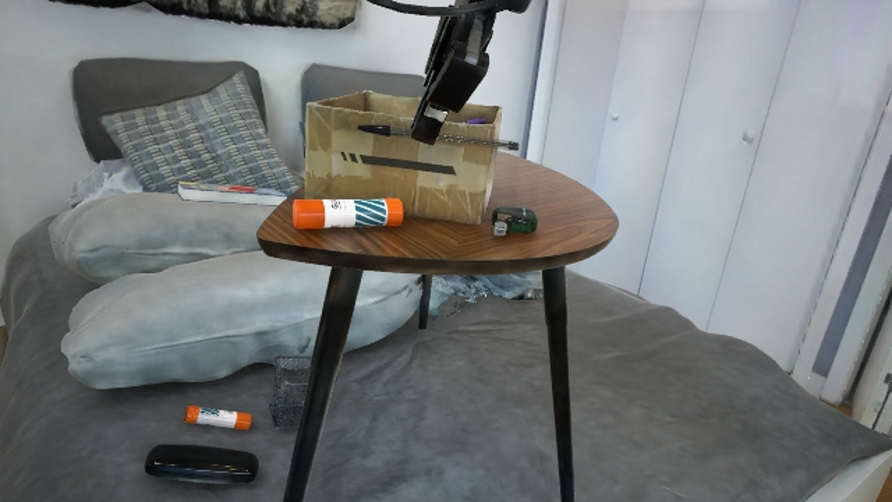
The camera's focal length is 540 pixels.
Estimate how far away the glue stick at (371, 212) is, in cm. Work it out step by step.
True size ≈ 7.7 cm
Edge pixels: (324, 213), (402, 212)
Apparent size = √((402 − 324)² + (213 − 212)²) = 78 px
Distance from the camera = focal length × true size / apparent size = 540 × 7.7 / 78 = 53.3 cm
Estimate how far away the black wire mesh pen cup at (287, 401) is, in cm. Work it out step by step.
True size ≈ 13.2 cm
Edge pixels: (284, 429), (293, 355)
Apparent size = √((293 − 284)² + (429 − 355)²) = 75 px
Distance from the camera = focal length × true size / apparent size = 540 × 13.2 / 75 = 95.0 cm
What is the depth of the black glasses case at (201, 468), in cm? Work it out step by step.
True size ≈ 5.8 cm
Edge pixels: (200, 482), (203, 445)
Apparent size = √((203 − 200)² + (482 − 445)²) = 37 px
Distance from the camera = focal length × true size / apparent size = 540 × 5.8 / 37 = 84.6 cm
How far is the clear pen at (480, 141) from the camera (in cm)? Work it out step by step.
True size ≈ 7.3 cm
Edge pixels: (437, 136), (518, 146)
Apparent size = √((518 − 437)² + (146 − 136)²) = 82 px
Distance from the camera = focal length × true size / apparent size = 540 × 7.3 / 82 = 48.1 cm
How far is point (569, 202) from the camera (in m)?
0.732
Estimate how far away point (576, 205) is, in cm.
72.2
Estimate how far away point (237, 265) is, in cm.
108.9
